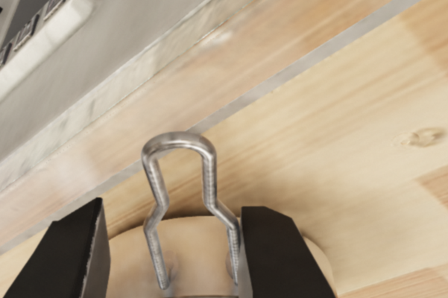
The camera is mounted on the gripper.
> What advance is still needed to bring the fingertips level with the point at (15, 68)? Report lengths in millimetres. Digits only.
150
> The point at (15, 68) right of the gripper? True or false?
False.
